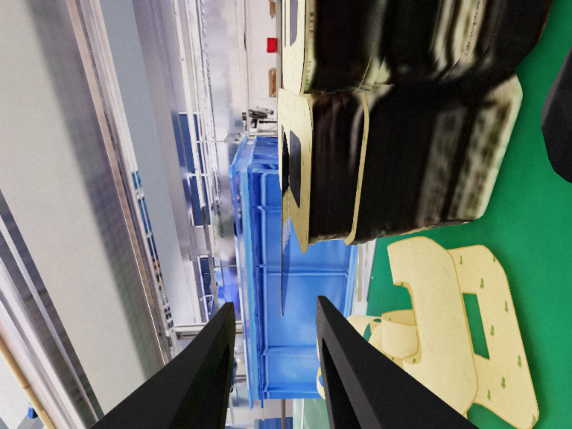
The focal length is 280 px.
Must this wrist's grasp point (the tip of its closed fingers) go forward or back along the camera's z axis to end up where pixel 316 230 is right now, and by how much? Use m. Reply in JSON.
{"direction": "forward", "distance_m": 0.045}

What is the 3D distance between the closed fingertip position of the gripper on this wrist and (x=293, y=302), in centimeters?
35.1

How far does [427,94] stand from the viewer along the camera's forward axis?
5.22 inches

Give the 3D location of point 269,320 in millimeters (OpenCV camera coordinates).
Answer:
(-26, 173, 464)

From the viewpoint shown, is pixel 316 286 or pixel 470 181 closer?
pixel 470 181

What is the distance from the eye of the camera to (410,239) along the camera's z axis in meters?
0.163

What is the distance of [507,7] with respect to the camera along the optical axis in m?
0.116

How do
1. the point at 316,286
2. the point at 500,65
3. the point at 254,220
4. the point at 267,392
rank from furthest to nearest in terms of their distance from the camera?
1. the point at 267,392
2. the point at 316,286
3. the point at 254,220
4. the point at 500,65

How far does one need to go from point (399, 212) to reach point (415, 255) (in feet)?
0.094

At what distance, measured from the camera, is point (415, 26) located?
11.1 centimetres

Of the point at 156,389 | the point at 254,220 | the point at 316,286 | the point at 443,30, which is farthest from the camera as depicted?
the point at 316,286

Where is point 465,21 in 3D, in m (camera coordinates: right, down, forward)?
(0.072, -0.077, 0.114)

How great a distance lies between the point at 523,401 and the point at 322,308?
12.3 centimetres

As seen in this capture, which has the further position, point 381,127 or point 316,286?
point 316,286

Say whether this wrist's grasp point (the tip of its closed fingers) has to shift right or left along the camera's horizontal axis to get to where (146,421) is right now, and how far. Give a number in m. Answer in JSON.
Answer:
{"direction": "left", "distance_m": 0.022}

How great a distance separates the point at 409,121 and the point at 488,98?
1.52 inches

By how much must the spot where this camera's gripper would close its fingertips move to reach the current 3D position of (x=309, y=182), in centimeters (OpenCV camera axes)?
(1.6, -5.4, 3.0)

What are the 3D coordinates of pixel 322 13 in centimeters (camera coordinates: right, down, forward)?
(1.3, -7.3, 10.4)

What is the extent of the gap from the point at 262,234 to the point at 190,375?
33.6 cm

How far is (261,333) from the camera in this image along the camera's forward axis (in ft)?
1.560

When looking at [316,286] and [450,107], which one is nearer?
[450,107]

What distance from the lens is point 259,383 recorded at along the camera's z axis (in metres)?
0.523

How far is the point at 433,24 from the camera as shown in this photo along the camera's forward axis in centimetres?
11.2

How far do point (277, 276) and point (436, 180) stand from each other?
317 millimetres

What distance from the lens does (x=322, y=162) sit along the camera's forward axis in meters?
0.142

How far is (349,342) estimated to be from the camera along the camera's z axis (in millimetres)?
74

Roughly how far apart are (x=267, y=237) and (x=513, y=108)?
0.312 m
